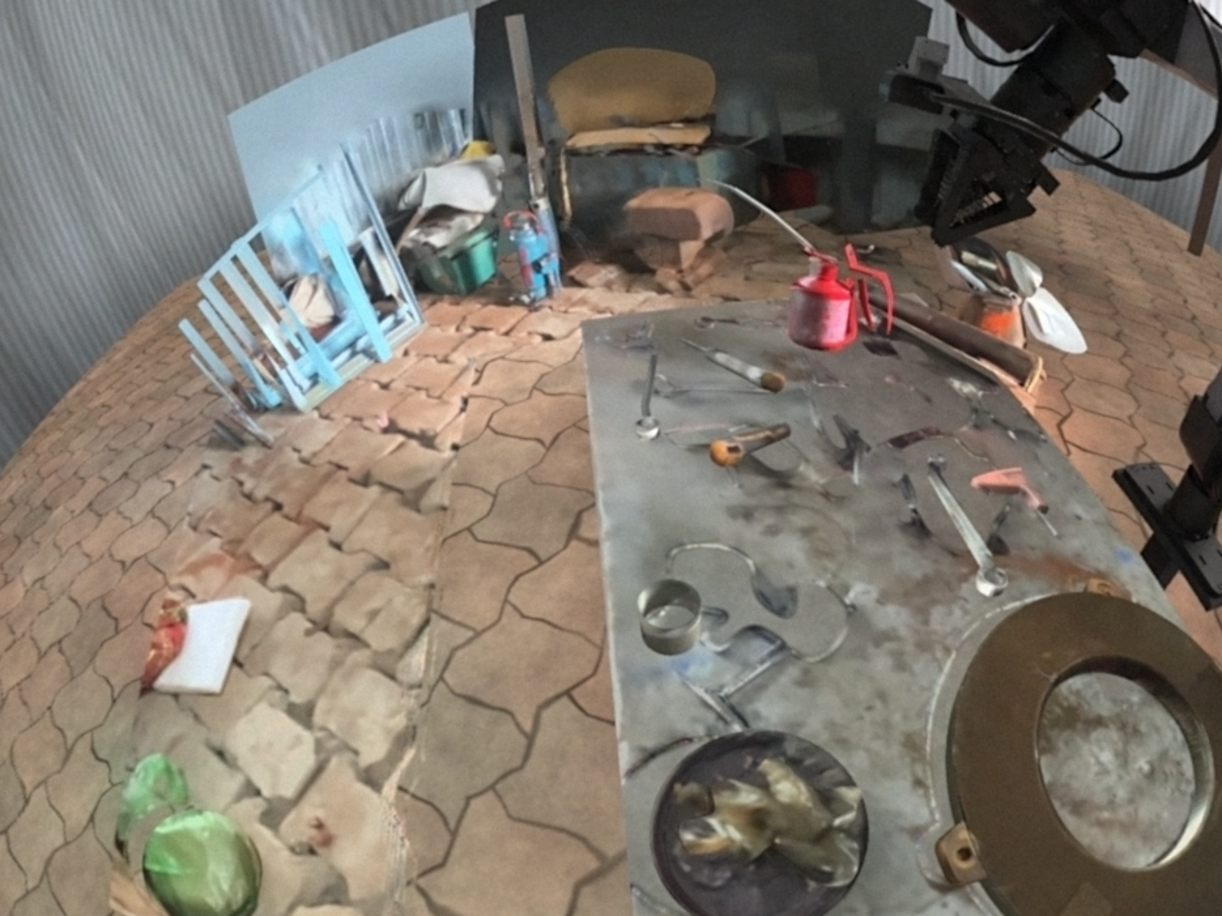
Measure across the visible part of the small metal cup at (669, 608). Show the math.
True size: about 6.1 cm
Edge pixels: (669, 578), (669, 655)
Size in pixels = 655 - 578 = 77 px
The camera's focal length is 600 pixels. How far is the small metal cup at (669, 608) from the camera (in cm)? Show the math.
Distance from the camera = focal length * true size / size in pixels = 600 * 6.1 / 77 = 47.5 cm
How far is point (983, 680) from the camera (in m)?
0.390
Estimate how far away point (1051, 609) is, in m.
0.419
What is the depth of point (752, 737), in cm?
38.7
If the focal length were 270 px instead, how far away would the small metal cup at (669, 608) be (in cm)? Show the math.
Distance from the camera = focal length * true size / size in pixels = 270 * 6.1 / 77 = 21.4 cm
